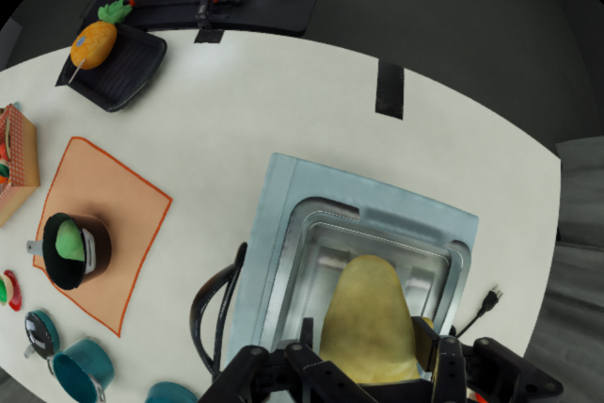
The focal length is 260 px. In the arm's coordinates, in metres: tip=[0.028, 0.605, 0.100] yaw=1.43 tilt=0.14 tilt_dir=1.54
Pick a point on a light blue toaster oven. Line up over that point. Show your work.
Light blue toaster oven: at (294, 179)
Spot straight below the gripper: (358, 324)
Offset right in the picture ≈ -0.044 m
Offset up in the picture ≈ 0.097 m
Picture right, in the arm's axes = (cos(yaw), sin(yaw)) = (cos(1.43), sin(1.43)) = (0.140, 0.990)
Picture up, in the arm's axes = (-sin(yaw), cos(yaw)) = (-0.990, 0.140)
Move = offset right * picture right + offset up * picture up = -0.044 * (0.140, 0.990) + 0.097 * (-0.990, 0.140) = (-0.102, -0.030) m
Goal = tip + move = (0.028, 0.605) + (-0.102, -0.030) = (-0.074, 0.575) m
Length of the move = sqrt((-0.102)^2 + (-0.030)^2) = 0.106 m
Lined up already (within 0.02 m)? 0.106 >= 0.02, so no
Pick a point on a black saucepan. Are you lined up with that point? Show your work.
Black saucepan: at (93, 266)
Spot straight below the gripper: (358, 324)
Offset right in the picture ≈ -0.316 m
Offset up in the picture ≈ 0.006 m
Picture right, in the arm's axes = (cos(yaw), sin(yaw)) = (cos(1.43), sin(1.43)) = (0.140, 0.990)
Picture up, in the arm's axes = (-sin(yaw), cos(yaw)) = (-0.990, 0.140)
Move = offset right * picture right + offset up * picture up = -0.316 * (0.140, 0.990) + 0.006 * (-0.990, 0.140) = (-0.050, -0.312) m
Goal = tip + move = (0.028, 0.605) + (-0.050, -0.312) = (-0.022, 0.293) m
Length of the move = sqrt((-0.050)^2 + (-0.312)^2) = 0.316 m
Lined up (within 0.02 m)? 0.316 >= 0.02, so no
